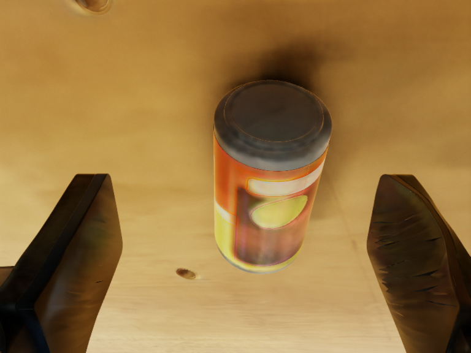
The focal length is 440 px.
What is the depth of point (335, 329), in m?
0.21
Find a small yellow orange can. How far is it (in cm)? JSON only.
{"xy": [257, 179], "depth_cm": 10.2}
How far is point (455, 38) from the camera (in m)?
0.10
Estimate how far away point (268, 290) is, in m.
0.20
